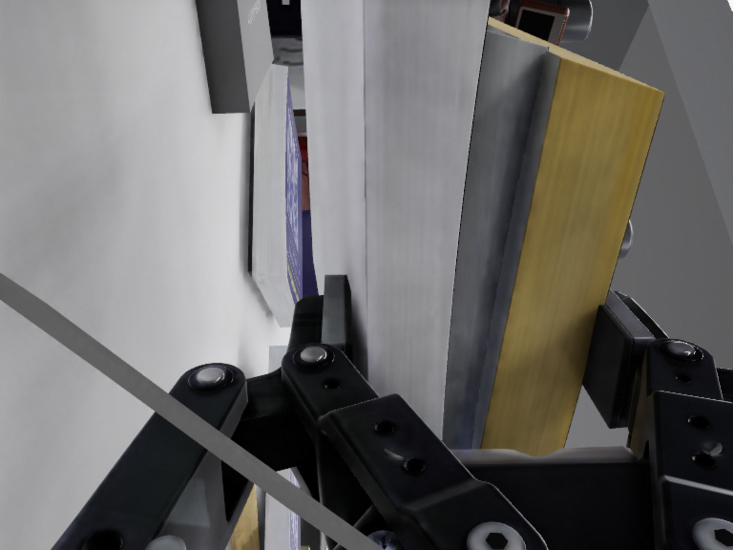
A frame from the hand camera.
How much space is there between your fingertips and the spot at (18, 426)? Answer: 13.6 cm
Robot, how far are your fingertips from the spot at (96, 130)? Answer: 17.4 cm
Suppose you drive the end effector forward by 20 cm. Would you still come up short of the spot at (212, 264)? Answer yes or no. Answer: yes
The spot at (212, 264) is on the left or the right of the end effector? Answer: left
